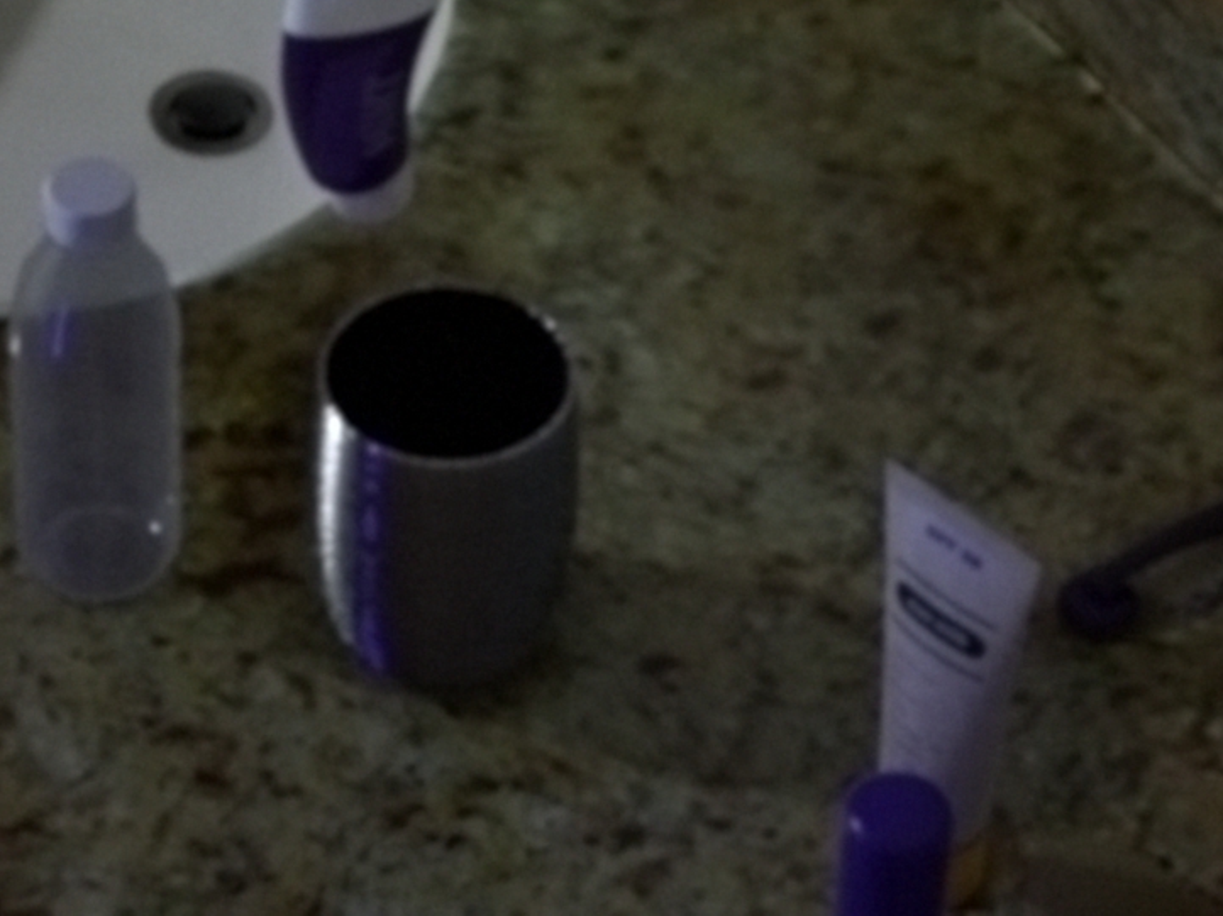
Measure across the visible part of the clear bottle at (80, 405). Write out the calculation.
Actual span: about 5.3 cm
Edge pixels: (8, 408), (181, 403)
Apparent span = sqrt((181 - 8)^2 + (408 - 403)^2) = 173 px
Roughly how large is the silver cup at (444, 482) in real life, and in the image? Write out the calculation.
Actual span: about 12.5 cm
Edge pixels: (444, 281), (444, 687)
Apparent span = 687 - 281 = 406 px
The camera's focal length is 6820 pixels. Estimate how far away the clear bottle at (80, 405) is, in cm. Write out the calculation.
Distance from the camera = focal length * actual span / apparent span = 6820 * 5.3 / 173 = 208.9 cm
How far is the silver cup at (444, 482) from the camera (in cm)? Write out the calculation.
Distance from the camera = focal length * actual span / apparent span = 6820 * 12.5 / 406 = 210.0 cm
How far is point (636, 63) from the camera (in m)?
2.326
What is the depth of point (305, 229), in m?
2.261
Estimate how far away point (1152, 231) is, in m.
2.273
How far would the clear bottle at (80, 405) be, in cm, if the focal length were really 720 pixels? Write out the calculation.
Distance from the camera = focal length * actual span / apparent span = 720 * 5.3 / 173 = 22.1 cm
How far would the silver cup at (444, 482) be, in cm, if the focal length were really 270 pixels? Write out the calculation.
Distance from the camera = focal length * actual span / apparent span = 270 * 12.5 / 406 = 8.3 cm
